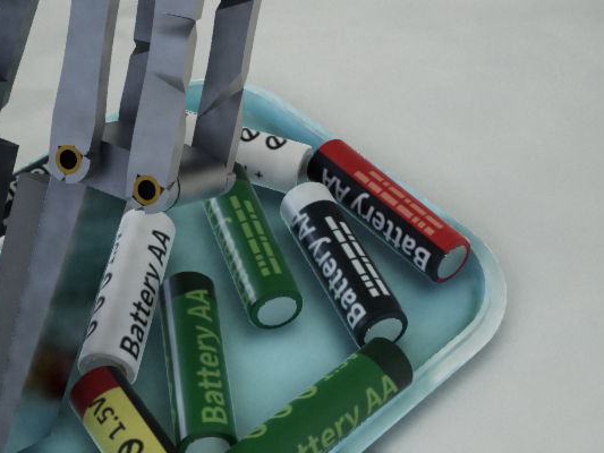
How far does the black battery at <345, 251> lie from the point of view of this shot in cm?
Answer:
around 35.2cm
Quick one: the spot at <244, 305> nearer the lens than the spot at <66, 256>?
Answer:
nope
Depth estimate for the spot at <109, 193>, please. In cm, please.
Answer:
around 28.9cm
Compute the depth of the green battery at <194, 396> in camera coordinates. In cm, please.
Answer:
around 32.1cm
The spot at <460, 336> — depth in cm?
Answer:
around 34.6cm
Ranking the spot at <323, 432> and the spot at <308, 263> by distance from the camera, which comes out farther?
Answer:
the spot at <308, 263>
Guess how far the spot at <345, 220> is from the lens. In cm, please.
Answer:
around 36.3cm
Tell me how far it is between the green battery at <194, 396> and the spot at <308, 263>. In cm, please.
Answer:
around 6.3cm
